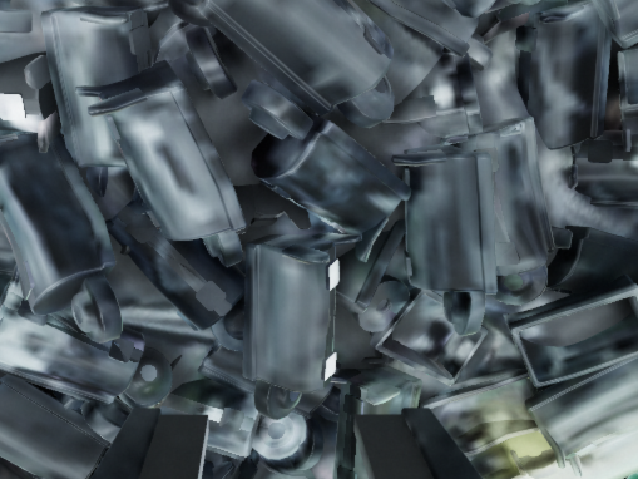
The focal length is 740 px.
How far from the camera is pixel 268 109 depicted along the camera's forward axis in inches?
4.44

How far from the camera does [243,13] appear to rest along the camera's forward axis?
4.11 inches

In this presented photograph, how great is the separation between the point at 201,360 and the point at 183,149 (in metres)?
0.055

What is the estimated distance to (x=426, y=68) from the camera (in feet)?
0.431

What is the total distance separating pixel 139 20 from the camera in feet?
0.381

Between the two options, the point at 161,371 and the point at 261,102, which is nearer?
the point at 261,102

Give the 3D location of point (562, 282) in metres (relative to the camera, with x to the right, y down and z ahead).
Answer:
(0.048, 0.009, 0.151)

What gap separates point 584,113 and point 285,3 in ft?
0.227

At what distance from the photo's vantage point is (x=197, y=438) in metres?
0.106

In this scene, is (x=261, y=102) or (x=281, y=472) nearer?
(x=261, y=102)

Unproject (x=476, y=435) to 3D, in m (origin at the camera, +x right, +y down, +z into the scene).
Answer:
(0.036, 0.045, 0.176)

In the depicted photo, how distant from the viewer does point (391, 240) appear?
141 millimetres

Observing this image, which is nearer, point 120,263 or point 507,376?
point 120,263

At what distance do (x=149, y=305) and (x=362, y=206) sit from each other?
43mm

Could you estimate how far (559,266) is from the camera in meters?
0.152

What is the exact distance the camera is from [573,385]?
0.536 feet

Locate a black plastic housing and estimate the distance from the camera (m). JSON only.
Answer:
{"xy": [342, 65], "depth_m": 0.109}

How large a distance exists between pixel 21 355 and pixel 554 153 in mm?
105
